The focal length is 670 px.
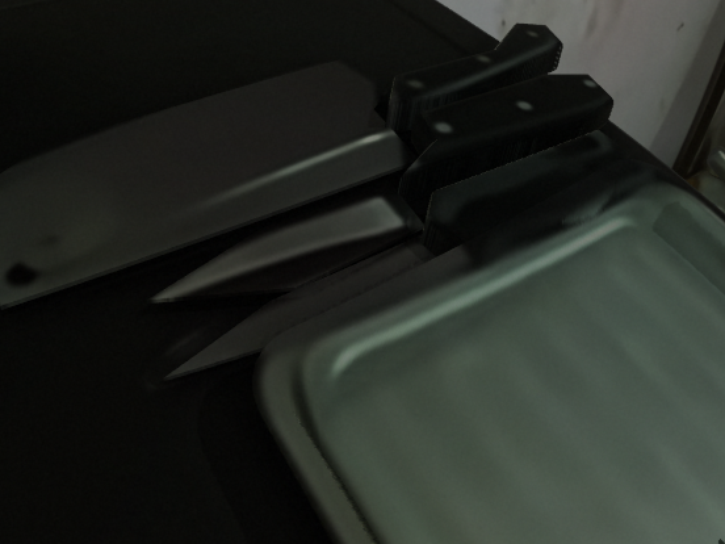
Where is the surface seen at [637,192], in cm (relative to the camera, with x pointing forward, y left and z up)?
(22.0, -9.6, 2.5)

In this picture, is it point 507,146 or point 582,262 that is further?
point 507,146

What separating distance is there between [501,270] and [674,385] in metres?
0.060

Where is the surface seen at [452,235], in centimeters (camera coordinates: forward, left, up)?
(18.9, -2.5, 1.0)

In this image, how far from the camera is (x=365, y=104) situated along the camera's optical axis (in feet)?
0.820

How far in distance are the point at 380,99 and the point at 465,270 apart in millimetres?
105

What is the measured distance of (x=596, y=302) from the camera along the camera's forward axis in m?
0.193

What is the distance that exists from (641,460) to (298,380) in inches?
3.48

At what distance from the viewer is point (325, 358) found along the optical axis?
154mm

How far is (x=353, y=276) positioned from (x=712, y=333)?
0.113m

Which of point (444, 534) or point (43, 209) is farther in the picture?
point (43, 209)

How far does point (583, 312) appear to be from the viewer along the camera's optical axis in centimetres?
19.0

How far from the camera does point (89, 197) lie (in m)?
0.193

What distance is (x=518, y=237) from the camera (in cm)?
18.7

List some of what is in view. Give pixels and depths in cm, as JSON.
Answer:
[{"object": "steel cleaver", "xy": [158, 170], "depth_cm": 20.7}]

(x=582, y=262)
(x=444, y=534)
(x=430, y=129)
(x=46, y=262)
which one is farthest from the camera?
(x=430, y=129)

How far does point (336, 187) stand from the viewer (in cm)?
21.2

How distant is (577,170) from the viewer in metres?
0.219
